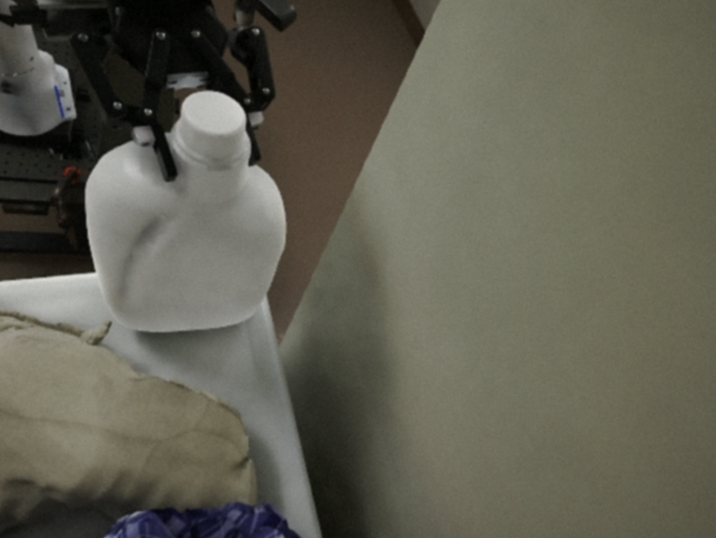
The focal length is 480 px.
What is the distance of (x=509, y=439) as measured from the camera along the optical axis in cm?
37.0

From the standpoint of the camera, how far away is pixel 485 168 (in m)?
0.364

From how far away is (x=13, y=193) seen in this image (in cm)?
100.2

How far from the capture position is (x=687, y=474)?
24.3cm

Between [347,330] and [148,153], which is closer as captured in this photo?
[148,153]

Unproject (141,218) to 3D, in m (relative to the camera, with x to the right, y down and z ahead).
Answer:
(-0.171, -0.039, 0.382)

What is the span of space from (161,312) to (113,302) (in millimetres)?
45

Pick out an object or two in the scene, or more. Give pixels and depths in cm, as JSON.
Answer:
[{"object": "white laundry detergent jug", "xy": [190, 222], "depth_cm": 39.1}]

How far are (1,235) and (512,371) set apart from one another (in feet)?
5.964

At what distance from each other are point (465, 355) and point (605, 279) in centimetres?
15.9

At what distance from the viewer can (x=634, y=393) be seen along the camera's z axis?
10.52 inches

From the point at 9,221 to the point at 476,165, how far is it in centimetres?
191.1

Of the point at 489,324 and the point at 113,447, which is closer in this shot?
the point at 489,324

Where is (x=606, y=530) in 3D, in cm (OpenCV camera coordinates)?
(15.7, 16.5, 29.4)

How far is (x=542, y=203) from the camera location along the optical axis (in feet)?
1.035

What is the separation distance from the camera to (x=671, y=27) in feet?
0.759

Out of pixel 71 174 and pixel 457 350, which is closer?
pixel 457 350

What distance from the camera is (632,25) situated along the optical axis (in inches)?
9.79
